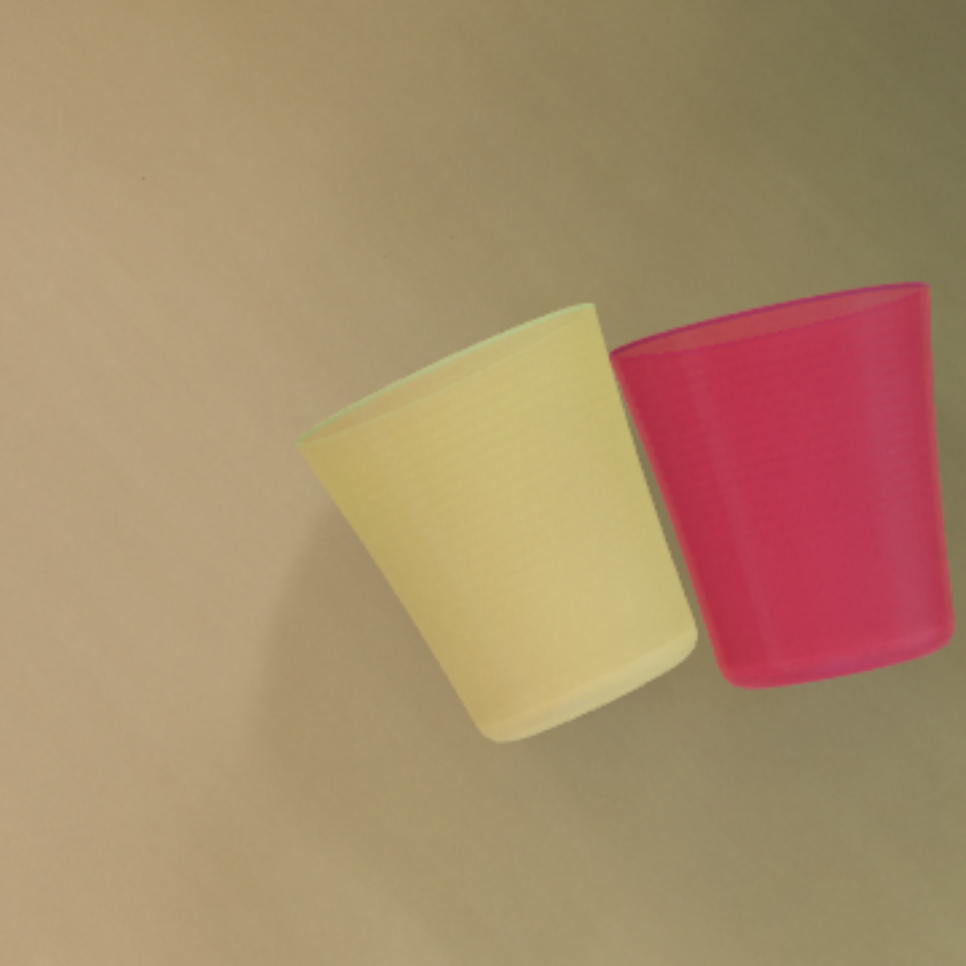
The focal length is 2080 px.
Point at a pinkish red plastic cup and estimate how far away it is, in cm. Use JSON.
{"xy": [723, 422], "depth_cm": 44.5}
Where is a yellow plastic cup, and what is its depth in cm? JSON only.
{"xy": [476, 454], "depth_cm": 43.7}
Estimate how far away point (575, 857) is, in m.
0.49
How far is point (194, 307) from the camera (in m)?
0.51
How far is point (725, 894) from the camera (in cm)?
48.9
